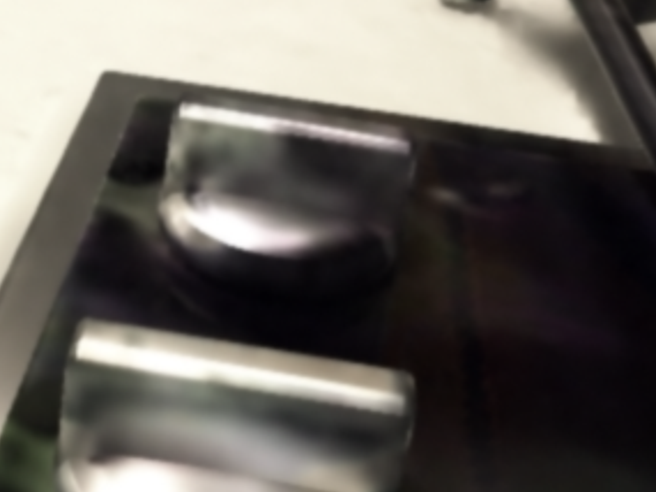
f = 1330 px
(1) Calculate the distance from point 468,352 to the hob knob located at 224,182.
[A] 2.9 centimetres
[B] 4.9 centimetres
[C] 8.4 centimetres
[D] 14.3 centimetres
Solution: [B]
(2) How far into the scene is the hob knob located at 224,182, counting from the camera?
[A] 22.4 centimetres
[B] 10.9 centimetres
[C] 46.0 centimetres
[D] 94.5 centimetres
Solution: [A]
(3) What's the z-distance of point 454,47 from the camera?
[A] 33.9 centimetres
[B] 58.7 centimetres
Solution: [A]
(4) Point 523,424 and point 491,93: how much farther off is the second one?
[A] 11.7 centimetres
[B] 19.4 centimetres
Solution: [A]
